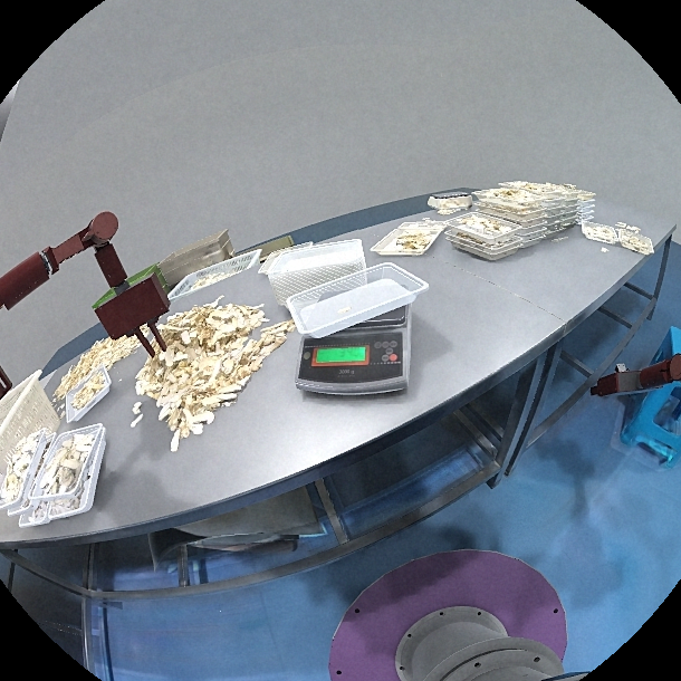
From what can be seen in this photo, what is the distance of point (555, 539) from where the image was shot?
62.8 cm

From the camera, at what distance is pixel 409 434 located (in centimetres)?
41.3

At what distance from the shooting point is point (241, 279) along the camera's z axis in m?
1.140

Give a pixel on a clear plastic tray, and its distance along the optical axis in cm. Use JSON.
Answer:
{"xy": [391, 286], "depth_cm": 55.7}

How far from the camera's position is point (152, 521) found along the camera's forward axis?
0.325 m

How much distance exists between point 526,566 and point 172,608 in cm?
129.7

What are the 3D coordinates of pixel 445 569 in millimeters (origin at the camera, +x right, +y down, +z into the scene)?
(252, 548, 496)

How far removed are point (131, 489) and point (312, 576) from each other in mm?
758

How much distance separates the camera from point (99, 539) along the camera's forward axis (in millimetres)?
309

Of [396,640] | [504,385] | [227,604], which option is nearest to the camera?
[396,640]

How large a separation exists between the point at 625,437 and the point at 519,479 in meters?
0.575

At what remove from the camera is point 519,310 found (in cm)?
53.2

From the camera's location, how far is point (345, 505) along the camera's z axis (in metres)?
1.006

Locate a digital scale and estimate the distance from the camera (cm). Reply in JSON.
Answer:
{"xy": [344, 361], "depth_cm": 46.0}

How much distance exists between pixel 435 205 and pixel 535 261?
0.835 metres

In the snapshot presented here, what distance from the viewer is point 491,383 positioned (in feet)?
1.432

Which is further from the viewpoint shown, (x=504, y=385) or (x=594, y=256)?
(x=504, y=385)

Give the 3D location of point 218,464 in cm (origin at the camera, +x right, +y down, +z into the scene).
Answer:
(-19.6, 20.0, 40.1)

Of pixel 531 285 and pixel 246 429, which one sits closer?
pixel 246 429

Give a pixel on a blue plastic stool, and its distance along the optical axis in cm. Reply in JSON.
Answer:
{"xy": [650, 428], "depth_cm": 63.6}

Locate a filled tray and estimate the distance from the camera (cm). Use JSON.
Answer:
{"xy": [37, 450], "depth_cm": 35.2}
